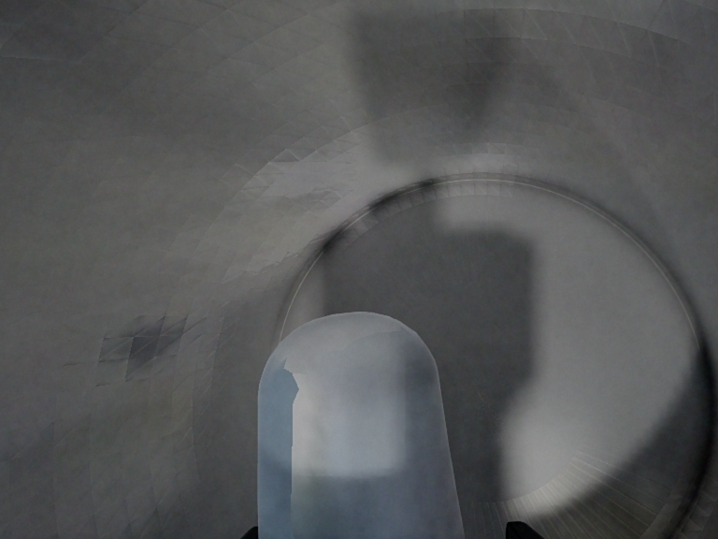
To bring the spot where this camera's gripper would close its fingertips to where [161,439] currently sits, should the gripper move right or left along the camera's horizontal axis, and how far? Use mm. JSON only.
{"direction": "left", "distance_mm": 78}

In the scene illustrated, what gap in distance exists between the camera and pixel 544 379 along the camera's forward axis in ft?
0.978

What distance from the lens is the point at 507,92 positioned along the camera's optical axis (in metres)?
0.211

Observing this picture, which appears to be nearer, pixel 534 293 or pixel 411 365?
pixel 411 365

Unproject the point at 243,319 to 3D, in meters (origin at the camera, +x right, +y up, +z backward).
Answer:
(-0.054, -0.023, -0.286)

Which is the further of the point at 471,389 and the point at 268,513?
the point at 471,389

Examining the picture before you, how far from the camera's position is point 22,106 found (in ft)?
0.421

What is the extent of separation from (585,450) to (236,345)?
0.173 m

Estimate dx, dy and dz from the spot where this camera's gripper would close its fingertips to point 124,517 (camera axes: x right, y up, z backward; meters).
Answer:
(-0.081, -0.031, -0.094)

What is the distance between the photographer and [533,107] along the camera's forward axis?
219 mm

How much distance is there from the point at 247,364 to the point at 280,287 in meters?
0.042

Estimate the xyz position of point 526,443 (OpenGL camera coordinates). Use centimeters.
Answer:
(8.2, -8.5, -29.8)

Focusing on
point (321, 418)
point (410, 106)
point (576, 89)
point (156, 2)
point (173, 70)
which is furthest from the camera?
point (410, 106)

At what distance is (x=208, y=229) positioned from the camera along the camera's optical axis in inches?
8.73

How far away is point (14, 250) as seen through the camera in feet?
0.488

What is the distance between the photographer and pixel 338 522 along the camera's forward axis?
82 millimetres

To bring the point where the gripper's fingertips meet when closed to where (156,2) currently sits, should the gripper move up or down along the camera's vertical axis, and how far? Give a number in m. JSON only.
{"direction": "up", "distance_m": 0.106}

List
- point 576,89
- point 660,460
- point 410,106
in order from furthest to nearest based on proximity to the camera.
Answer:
point 660,460 > point 410,106 > point 576,89

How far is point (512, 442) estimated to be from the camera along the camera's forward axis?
299 millimetres

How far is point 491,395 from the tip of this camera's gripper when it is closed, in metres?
0.205

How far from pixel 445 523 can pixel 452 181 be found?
245 millimetres

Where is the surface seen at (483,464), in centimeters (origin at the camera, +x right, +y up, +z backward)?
(6.2, -9.6, -30.1)

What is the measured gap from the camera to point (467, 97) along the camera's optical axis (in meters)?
0.218

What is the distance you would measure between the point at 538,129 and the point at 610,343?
117mm

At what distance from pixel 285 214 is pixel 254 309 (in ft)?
0.180

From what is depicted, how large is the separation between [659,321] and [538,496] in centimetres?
10.2

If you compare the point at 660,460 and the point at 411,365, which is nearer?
the point at 411,365
